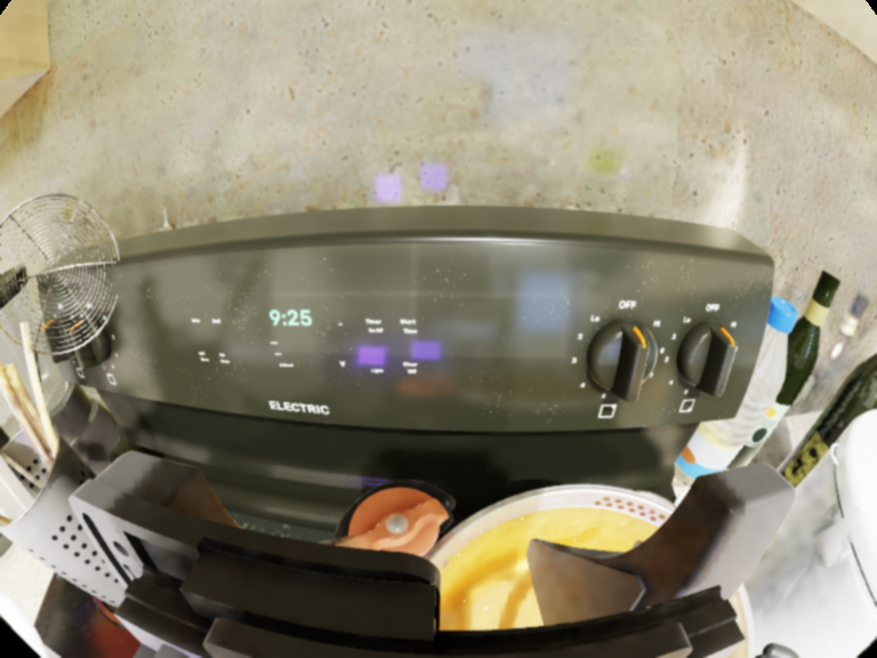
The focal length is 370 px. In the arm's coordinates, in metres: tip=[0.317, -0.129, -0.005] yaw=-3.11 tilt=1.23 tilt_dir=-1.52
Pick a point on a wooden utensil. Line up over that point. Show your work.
Wooden utensil: at (47, 459)
Spot straight below the gripper: (445, 580)
Gap right in the picture ≈ -0.380 m
Gap up in the picture ≈ 0.015 m
Picture right, in the arm's axes = (cos(yaw), sin(yaw)) = (cos(-3.11), sin(-3.11)) = (-1.000, -0.032)
Picture up, in the arm's axes = (-sin(yaw), cos(yaw)) = (0.032, -1.000)
Move = gap right × picture right + gap up × picture up = -0.380 × (-1.000, -0.032) + 0.015 × (0.032, -1.000) = (0.380, -0.003) m
Goal = tip + move = (0.317, -0.129) + (0.380, -0.003) = (0.697, -0.132) m
Length of the move = √(0.380² + (-0.003)²) = 0.380 m
Lined up before moving (within 0.02 m)? 0.380 ≥ 0.02, so no
